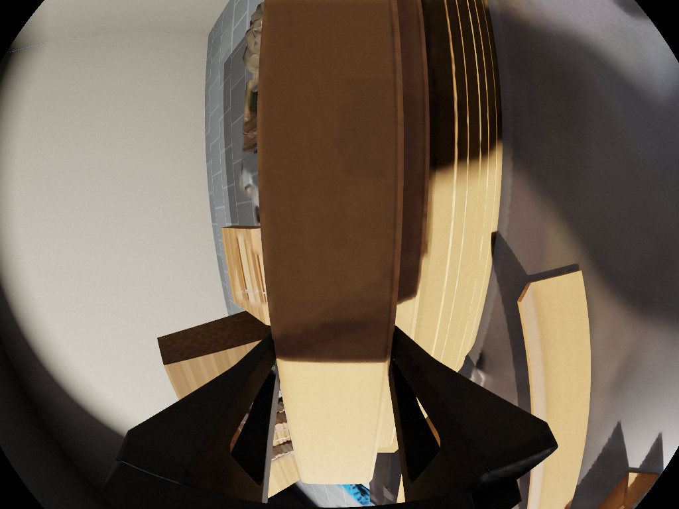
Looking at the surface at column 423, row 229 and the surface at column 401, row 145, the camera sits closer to the surface at column 401, row 145.
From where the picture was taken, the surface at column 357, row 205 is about 0.082 meters away.
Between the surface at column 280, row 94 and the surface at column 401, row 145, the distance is 0.041 meters.
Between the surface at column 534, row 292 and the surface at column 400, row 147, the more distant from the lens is the surface at column 534, row 292.
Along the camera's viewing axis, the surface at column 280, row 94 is 0.072 meters out.
